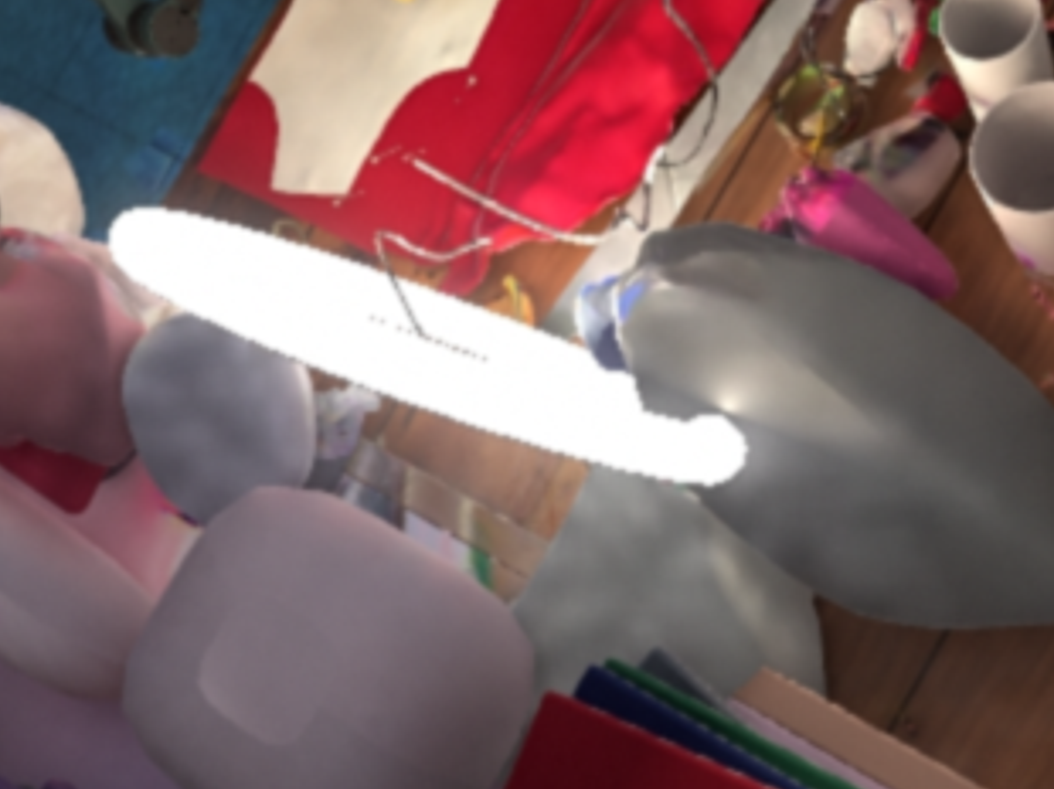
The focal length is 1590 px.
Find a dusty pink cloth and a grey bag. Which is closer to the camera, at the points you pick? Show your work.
Dusty pink cloth: at (32, 372), depth ≈ 141.0 cm
Grey bag: at (885, 505), depth ≈ 127.0 cm
Compare the depths: 127.0 < 141.0
Closer: grey bag
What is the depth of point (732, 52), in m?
1.58
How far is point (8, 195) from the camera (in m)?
1.64
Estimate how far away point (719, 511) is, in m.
1.30
